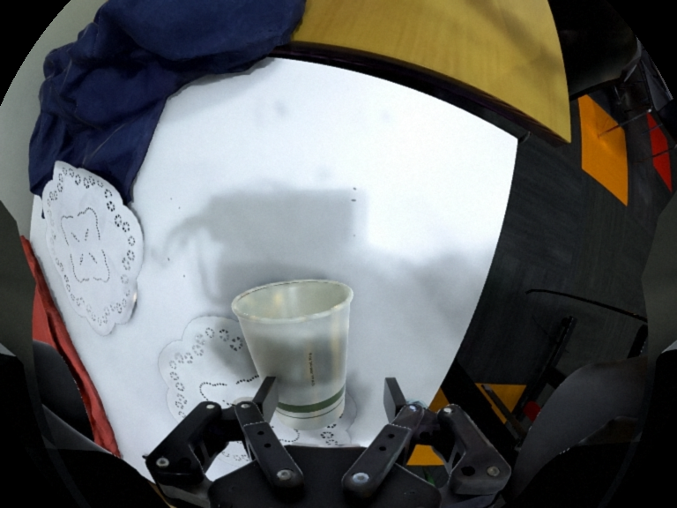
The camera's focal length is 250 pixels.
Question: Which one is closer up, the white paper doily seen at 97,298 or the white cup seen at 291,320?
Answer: The white cup, I think.

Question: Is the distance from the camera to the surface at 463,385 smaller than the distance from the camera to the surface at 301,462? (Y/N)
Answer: N

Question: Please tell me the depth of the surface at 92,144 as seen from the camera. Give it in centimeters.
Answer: It's 20.7 cm away.

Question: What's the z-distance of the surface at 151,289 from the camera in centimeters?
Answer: About 23.1 cm.

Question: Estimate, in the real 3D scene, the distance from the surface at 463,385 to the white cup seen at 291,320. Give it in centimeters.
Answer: Close to 58.2 cm.

